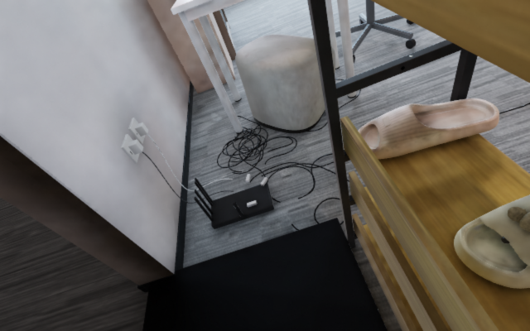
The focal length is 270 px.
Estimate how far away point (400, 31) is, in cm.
173.8
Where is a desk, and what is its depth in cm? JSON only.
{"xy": [185, 9], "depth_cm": 116.5}
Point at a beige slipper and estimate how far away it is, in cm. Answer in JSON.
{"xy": [428, 123], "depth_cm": 59.2}
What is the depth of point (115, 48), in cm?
121.7
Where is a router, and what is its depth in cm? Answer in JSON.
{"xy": [260, 204], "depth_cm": 119.3}
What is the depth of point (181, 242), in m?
1.189
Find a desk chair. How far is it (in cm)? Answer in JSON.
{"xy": [368, 22], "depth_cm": 187.7}
